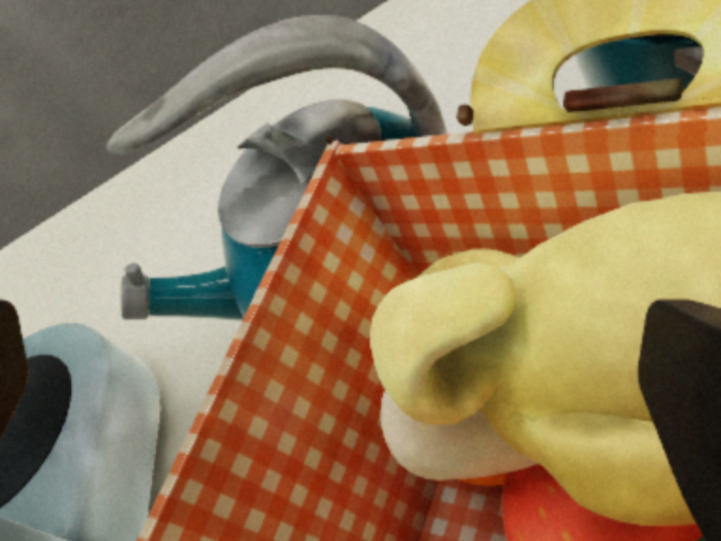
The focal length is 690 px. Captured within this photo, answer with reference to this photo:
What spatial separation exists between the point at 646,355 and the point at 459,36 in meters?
0.343

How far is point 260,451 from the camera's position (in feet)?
0.594

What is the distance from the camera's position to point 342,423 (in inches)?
7.94

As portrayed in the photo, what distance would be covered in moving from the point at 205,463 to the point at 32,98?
85.3cm

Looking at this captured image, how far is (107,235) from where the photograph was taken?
45.7 centimetres

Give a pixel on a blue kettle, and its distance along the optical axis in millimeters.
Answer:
[218, 76], 219 millimeters

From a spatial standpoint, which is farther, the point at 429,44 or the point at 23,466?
the point at 429,44

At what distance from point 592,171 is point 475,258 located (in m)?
0.039

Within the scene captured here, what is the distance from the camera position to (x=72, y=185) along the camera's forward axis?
3.220 feet

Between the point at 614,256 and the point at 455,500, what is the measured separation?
0.119 meters

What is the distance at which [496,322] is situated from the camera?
14.1cm

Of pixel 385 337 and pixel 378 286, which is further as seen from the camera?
pixel 378 286

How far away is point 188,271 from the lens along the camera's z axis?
1.274ft

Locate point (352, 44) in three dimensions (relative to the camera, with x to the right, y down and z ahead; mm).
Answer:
(-3, -72, 219)

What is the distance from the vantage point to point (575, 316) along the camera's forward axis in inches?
5.41

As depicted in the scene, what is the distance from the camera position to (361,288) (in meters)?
0.211

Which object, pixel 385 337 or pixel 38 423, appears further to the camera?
pixel 38 423

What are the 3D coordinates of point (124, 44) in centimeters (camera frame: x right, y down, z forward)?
(-29.4, -28.2, 86.8)
